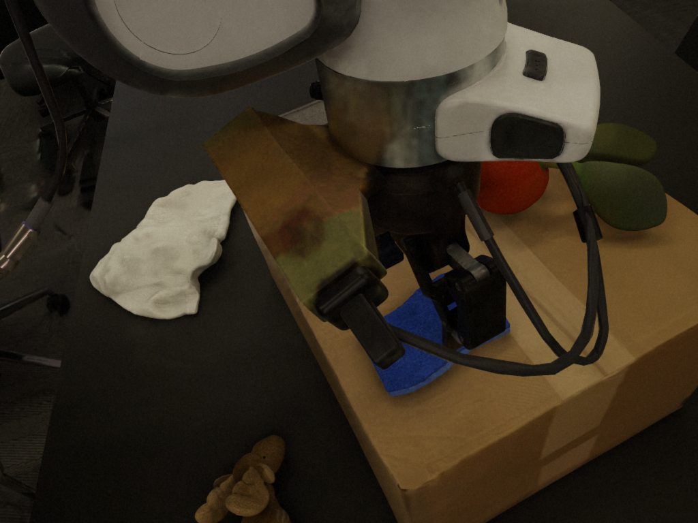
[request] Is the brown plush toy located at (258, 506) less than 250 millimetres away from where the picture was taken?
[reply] Nope
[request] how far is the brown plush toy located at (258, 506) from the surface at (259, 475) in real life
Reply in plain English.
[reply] About 41 millimetres.
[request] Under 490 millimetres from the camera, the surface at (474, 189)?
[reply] Yep
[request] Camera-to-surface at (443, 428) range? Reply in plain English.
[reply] Depth: 394 millimetres.
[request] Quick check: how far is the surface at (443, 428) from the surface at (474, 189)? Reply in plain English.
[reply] Roughly 194 millimetres.
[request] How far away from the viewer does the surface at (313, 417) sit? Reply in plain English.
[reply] The depth is 696 millimetres.
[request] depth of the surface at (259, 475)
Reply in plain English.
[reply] It's 603 millimetres away.
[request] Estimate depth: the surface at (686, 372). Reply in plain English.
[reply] It's roughly 512 millimetres from the lens.
